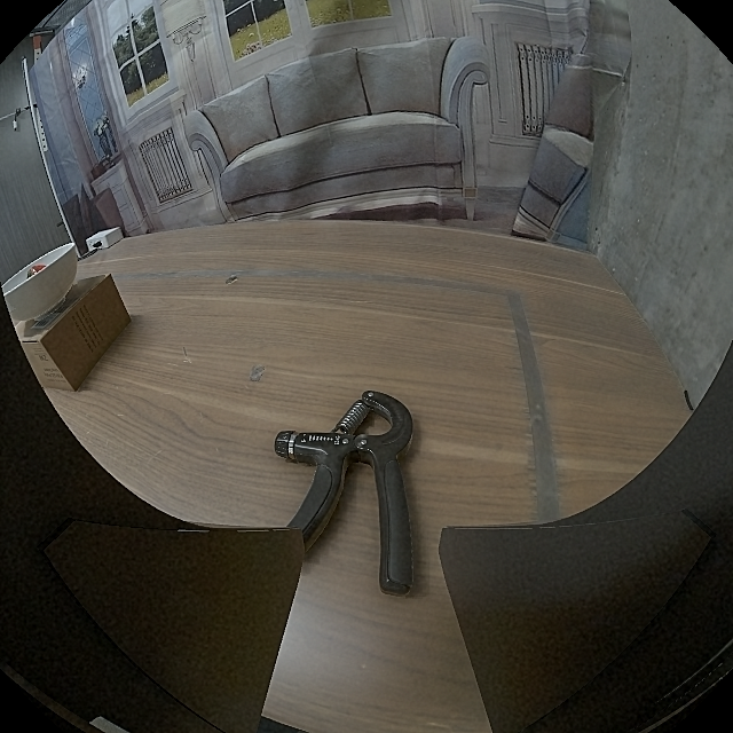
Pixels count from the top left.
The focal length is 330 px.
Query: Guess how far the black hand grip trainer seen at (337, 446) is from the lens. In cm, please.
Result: 22.5 centimeters
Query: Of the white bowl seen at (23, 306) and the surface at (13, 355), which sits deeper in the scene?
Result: The white bowl seen at (23, 306)
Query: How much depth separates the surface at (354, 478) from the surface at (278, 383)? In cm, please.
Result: 7.4 centimeters
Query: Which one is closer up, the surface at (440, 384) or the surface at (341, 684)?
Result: The surface at (341, 684)
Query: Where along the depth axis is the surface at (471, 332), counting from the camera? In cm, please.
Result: 35.0 centimeters
